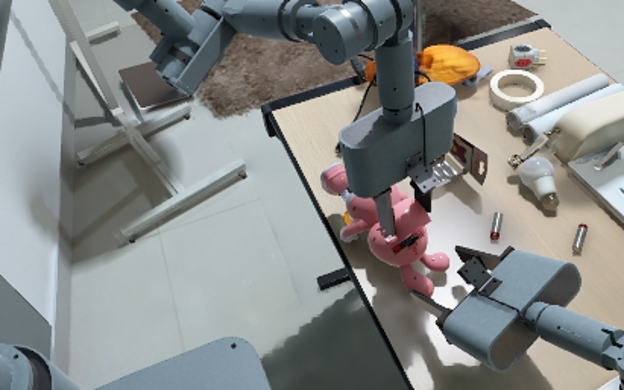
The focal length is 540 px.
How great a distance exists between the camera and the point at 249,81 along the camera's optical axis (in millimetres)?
2412

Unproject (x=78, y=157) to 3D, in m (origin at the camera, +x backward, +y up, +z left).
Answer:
(-2.173, 0.152, 0.933)

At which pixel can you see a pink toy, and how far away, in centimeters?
(330, 181), 83.0 centimeters

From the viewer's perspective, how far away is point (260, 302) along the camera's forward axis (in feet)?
5.56

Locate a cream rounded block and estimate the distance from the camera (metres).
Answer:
(586, 119), 0.913 metres

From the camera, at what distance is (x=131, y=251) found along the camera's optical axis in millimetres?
1877

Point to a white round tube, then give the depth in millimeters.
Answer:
(545, 102), 1001 millimeters

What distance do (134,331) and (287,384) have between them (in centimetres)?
51.8

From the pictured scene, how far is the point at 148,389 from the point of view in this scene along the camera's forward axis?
3.877 feet

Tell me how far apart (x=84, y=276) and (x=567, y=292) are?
63.48 inches

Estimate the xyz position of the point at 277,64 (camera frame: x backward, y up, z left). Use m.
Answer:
(-2.476, 0.601, 0.160)

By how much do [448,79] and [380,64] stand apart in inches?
20.68

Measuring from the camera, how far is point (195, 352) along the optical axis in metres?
1.23

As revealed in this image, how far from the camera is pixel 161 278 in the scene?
179.1cm

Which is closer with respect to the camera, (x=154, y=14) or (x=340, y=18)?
(x=340, y=18)

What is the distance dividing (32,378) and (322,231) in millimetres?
1257

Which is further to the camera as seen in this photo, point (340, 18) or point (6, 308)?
point (6, 308)

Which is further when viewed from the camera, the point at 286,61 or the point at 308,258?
the point at 286,61

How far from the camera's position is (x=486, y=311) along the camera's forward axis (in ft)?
2.07

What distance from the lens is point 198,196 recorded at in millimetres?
1959
